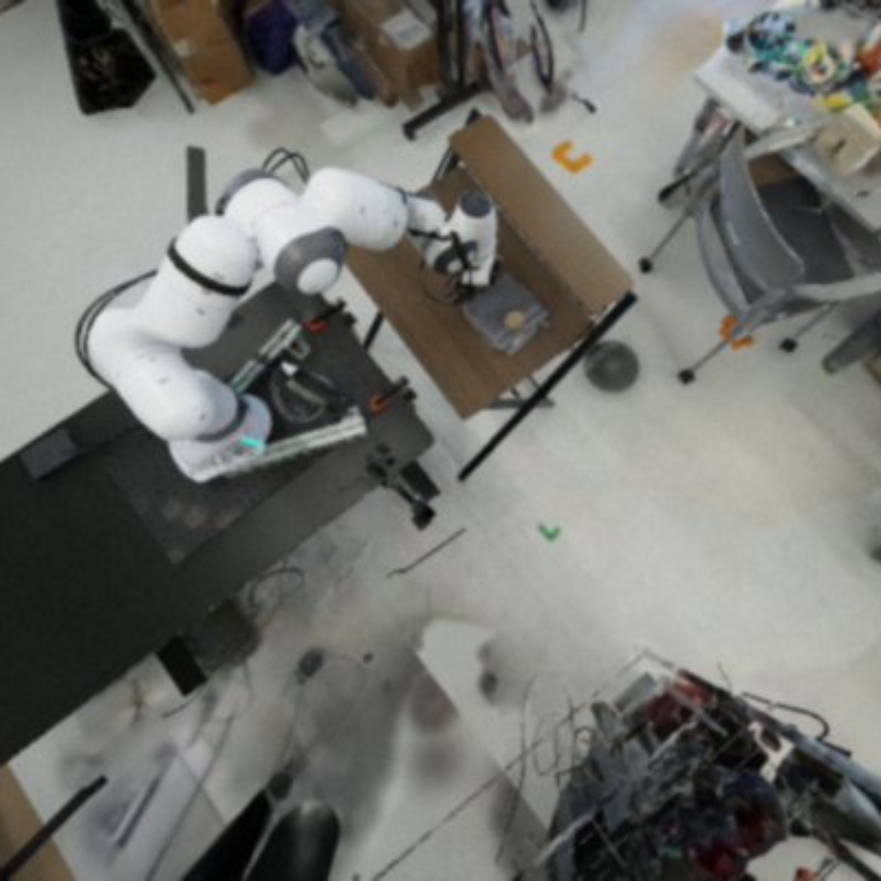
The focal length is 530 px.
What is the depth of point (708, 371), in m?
2.188
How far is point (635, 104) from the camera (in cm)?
246.4
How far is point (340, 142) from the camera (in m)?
2.347
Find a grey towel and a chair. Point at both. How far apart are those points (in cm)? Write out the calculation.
Grey towel: at (492, 313), depth: about 140.3 cm
Chair: at (782, 276), depth: about 148.6 cm
Gap across the image: about 82.5 cm
Depth gap = 148.6 - 140.3 = 8.3 cm
Distance = sqrt(gap across the image^2 + depth gap^2) = sqrt(82.5^2 + 8.3^2) = 82.9 cm
